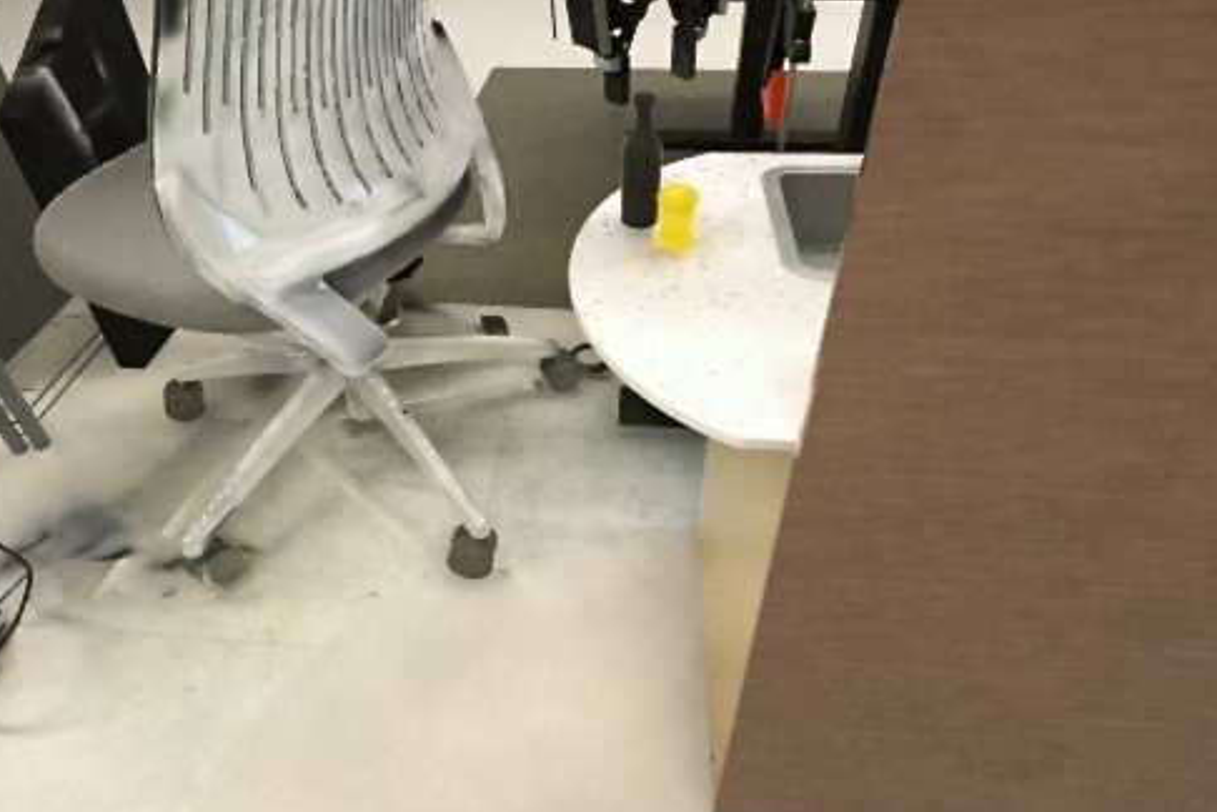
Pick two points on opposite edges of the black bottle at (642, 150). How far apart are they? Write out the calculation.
Physical span: about 10.9 cm
Endpoints: (642, 92), (642, 227)
Span in the image = 227 - 92 = 135 px
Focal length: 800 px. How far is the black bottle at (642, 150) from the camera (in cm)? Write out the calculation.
Depth = focal length * physical span / span in the image = 800 * 10.9 / 135 = 64.6 cm
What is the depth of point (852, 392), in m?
0.441
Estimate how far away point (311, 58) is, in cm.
76.5
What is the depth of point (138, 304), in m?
0.851
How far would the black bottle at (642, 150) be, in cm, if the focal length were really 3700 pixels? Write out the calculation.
Depth = focal length * physical span / span in the image = 3700 * 10.9 / 135 = 298.7 cm
